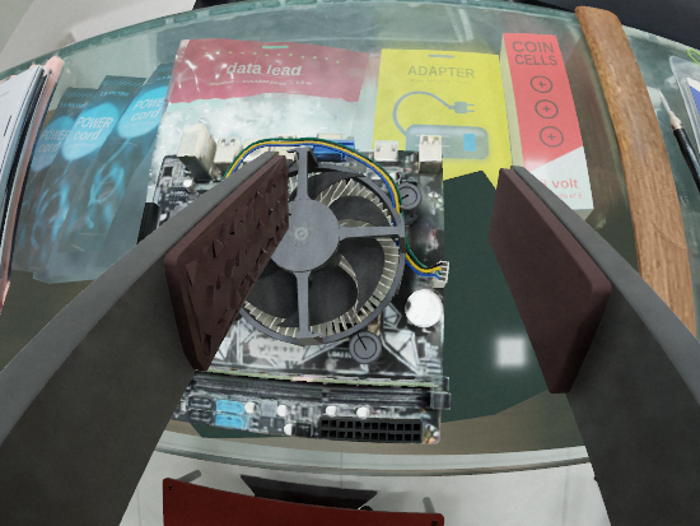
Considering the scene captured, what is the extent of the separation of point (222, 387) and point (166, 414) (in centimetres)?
16.7

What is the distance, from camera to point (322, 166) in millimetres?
198

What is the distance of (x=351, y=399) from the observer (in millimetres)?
195

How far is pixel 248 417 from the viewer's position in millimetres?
201

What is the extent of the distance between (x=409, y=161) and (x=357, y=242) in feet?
0.26

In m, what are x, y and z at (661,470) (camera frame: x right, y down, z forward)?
(0.030, 0.020, 0.026)

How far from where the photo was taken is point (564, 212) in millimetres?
62

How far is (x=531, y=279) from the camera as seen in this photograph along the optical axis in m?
0.06

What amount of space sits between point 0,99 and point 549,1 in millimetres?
538

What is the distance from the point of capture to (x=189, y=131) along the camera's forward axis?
0.693 feet

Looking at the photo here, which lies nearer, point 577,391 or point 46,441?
point 46,441

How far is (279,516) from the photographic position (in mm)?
645

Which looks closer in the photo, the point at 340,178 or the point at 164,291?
the point at 164,291

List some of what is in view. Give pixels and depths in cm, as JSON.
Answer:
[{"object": "pink sheet", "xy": [56, 64], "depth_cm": 30.0}]

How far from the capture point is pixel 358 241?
0.600ft

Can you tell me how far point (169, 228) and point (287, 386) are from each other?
161mm

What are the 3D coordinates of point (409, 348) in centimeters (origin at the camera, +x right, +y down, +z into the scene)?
(3.1, 4.5, 20.5)

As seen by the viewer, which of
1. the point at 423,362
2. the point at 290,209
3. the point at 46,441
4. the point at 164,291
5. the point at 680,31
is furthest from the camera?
the point at 680,31
